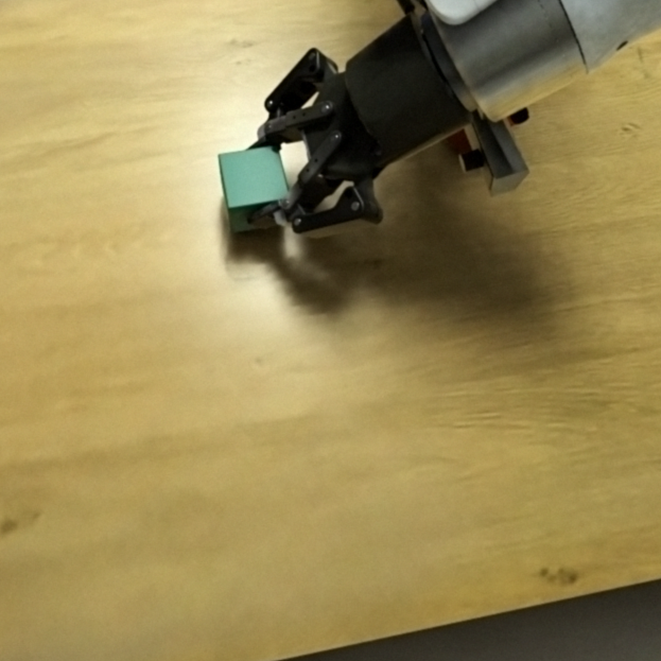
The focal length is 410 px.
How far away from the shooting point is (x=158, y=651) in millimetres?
299

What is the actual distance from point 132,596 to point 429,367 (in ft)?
0.889

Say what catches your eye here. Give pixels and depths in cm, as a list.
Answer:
- green block [265, 185]: 29.9 cm

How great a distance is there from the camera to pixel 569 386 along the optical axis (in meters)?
0.380

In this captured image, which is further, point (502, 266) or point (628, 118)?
point (628, 118)

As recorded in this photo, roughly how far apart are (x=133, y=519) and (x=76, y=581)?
5.1cm

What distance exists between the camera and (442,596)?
338 mm

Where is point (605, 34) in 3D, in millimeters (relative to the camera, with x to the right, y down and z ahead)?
(121, -135, 184)

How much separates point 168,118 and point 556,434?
0.437 metres

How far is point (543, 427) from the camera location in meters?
0.371

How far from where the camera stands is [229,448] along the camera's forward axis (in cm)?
32.5

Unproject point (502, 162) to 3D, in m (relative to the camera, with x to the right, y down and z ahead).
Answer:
(0.113, -0.118, 0.284)

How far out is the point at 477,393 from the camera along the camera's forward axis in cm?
36.6

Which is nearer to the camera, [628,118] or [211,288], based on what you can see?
[211,288]

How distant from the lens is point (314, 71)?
266 millimetres

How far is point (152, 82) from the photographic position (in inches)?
14.15

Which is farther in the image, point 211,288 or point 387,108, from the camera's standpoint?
point 211,288

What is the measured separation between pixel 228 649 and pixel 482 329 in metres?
0.296
